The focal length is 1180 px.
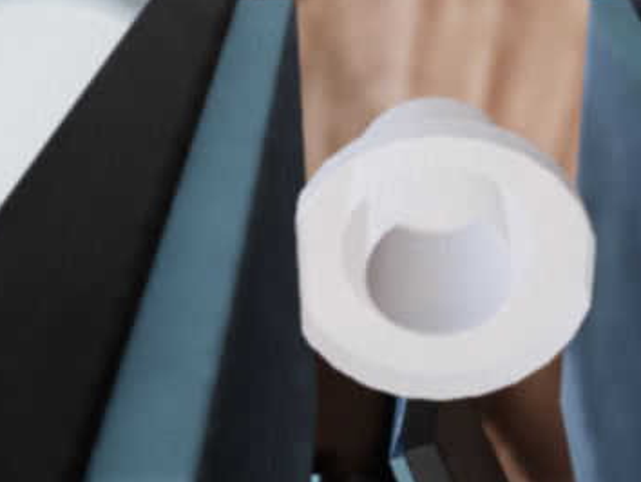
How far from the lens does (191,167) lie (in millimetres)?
46

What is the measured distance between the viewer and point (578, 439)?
0.069m

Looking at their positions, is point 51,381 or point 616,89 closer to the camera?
point 51,381

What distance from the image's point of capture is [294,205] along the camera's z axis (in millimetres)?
61

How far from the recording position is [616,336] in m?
0.056

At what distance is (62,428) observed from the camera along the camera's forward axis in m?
0.032

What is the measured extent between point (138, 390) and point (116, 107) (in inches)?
0.70

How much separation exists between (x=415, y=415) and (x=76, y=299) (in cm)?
12.0

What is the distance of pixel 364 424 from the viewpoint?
162 mm

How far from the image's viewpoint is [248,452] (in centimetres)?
4.2

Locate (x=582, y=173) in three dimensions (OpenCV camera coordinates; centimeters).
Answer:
(1.5, -0.4, 6.6)

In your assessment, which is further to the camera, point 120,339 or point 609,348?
point 609,348

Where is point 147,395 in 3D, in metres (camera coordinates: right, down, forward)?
(-0.005, 0.004, 0.035)

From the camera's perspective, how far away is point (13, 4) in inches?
3.88
